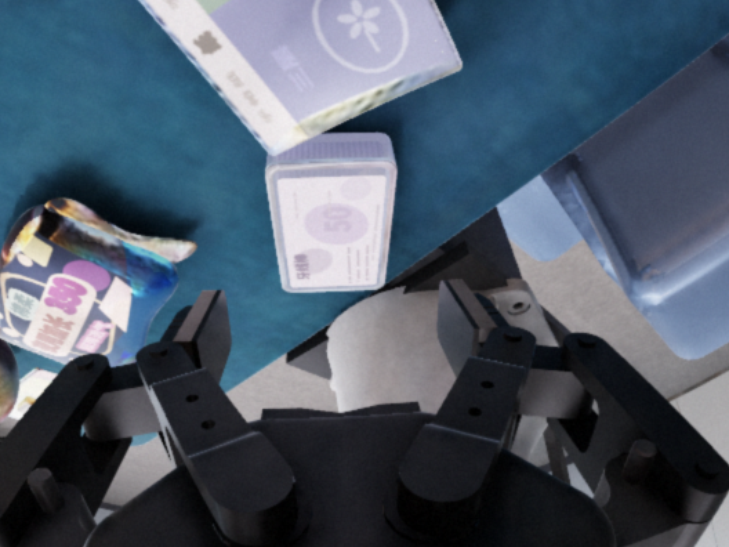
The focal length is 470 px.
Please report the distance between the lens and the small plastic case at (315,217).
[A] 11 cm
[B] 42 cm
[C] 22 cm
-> [C]
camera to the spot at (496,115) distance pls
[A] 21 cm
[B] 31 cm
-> [A]
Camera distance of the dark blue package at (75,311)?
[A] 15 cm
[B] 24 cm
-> [B]
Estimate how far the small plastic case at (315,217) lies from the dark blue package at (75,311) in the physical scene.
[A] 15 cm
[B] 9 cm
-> [A]
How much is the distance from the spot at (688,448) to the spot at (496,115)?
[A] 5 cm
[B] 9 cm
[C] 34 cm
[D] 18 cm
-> [D]
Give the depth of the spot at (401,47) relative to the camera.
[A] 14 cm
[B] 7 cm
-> [A]
